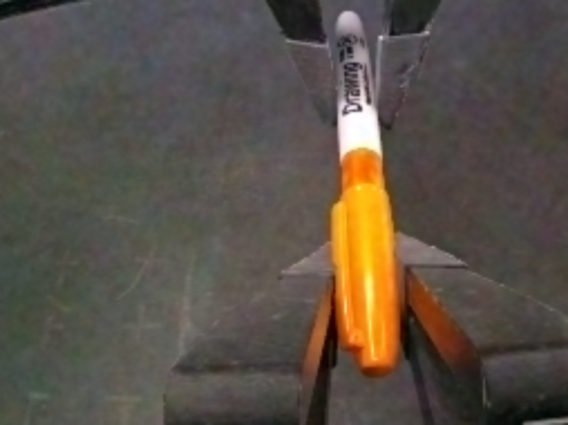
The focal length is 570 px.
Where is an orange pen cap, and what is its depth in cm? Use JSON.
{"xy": [363, 318], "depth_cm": 12.1}
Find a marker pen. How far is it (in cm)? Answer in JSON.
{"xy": [352, 88], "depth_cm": 16.9}
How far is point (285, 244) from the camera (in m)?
0.293
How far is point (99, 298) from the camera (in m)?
0.279
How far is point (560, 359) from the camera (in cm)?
7.6
